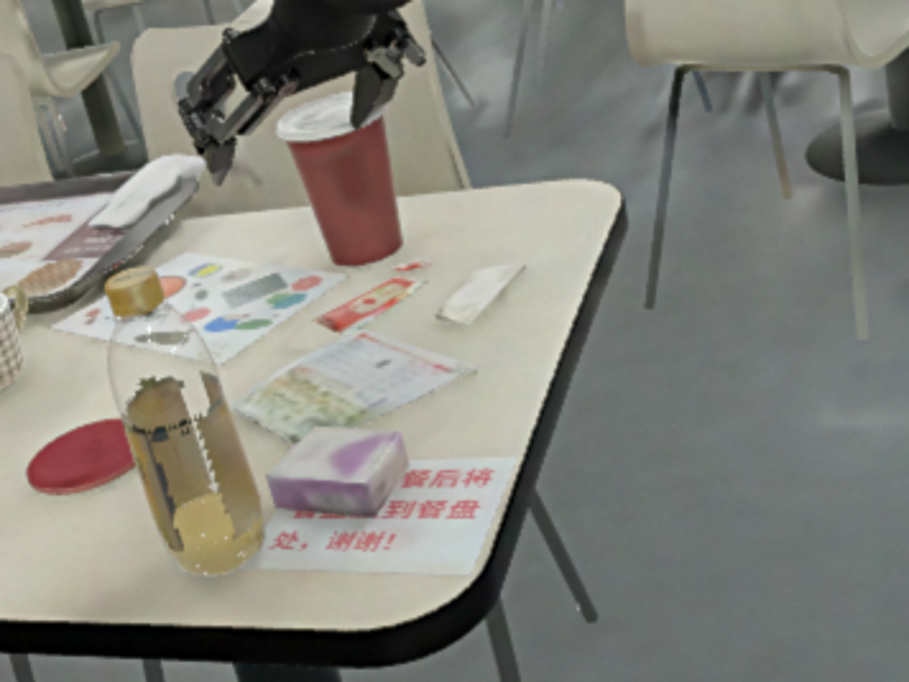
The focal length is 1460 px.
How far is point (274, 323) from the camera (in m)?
1.117
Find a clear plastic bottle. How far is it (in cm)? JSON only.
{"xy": [208, 540], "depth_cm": 80.5}
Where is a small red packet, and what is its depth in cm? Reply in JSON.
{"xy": [356, 318], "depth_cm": 108.4}
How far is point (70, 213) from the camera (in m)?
1.487
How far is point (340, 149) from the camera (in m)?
1.133
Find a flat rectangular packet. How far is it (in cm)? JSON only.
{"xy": [384, 381], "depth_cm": 97.8}
